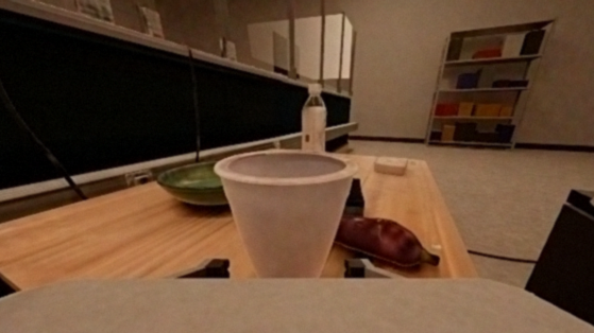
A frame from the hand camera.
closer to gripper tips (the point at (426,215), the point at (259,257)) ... The point at (259,257)
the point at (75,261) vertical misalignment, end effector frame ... Down: 29 mm
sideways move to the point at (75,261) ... Left: 234 mm
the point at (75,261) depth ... 235 mm
